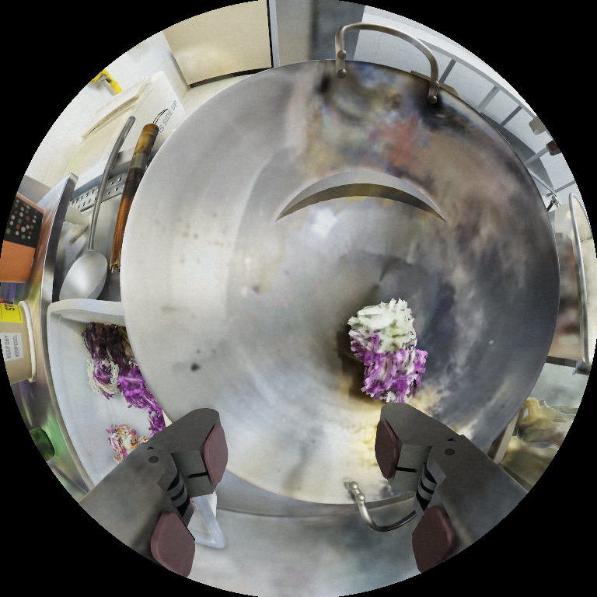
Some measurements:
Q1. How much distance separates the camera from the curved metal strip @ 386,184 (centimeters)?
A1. 20.2 centimetres

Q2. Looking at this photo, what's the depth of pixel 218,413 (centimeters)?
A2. 10.7 centimetres

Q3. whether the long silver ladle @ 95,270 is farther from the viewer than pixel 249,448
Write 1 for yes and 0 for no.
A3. 1

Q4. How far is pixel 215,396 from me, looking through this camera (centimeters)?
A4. 16.5 centimetres

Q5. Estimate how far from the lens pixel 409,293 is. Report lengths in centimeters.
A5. 24.1 centimetres

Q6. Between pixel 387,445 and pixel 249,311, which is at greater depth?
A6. pixel 249,311

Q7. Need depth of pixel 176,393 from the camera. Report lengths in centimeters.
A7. 13.9 centimetres

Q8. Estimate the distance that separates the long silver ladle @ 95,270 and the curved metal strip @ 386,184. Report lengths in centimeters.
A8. 51.0 centimetres

